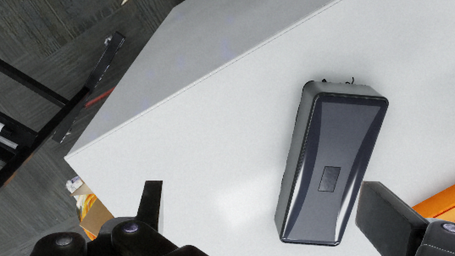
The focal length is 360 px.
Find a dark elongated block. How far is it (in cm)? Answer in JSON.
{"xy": [311, 194], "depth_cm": 25.8}
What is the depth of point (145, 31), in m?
1.26
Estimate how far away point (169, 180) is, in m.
0.29
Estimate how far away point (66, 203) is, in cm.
161.4
